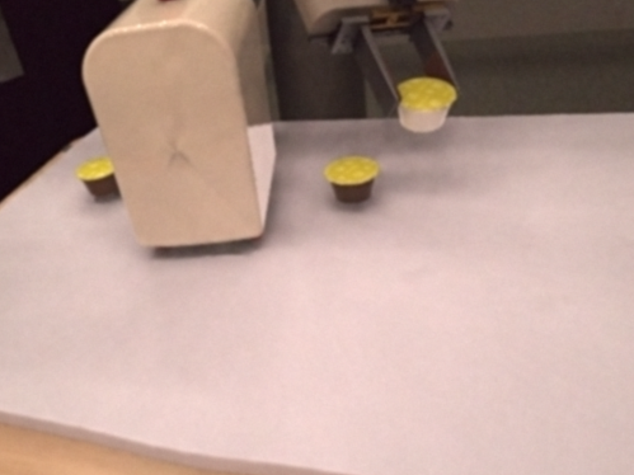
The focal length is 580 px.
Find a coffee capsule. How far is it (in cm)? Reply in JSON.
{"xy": [353, 183], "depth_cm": 53.7}
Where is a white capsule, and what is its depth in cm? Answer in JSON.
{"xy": [428, 95], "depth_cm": 50.0}
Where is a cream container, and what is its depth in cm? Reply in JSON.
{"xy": [174, 175], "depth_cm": 48.7}
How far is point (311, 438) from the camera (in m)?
0.361
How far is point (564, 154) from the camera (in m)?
0.587
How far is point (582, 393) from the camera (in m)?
0.357
